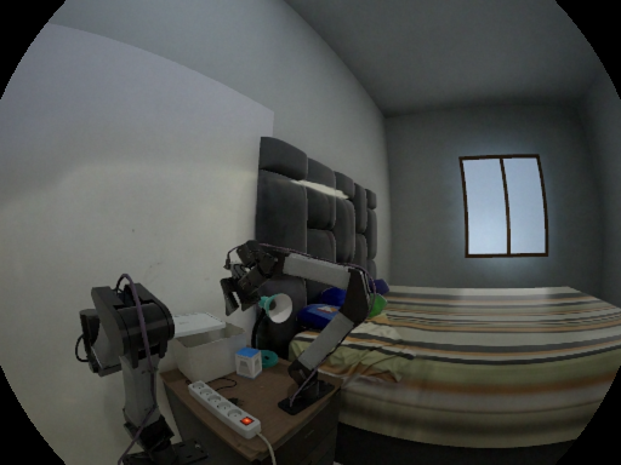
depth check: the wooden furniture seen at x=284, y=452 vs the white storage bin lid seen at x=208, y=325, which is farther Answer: The white storage bin lid is further away.
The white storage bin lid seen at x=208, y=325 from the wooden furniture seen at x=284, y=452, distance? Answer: I'd say 45.3 cm.
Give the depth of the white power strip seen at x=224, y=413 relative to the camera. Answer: Estimated at 44.4 cm.
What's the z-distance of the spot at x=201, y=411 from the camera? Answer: It's 47.0 cm away.
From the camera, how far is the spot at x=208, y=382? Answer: It's roughly 62.2 cm from the lens.
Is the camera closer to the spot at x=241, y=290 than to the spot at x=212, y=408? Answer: no
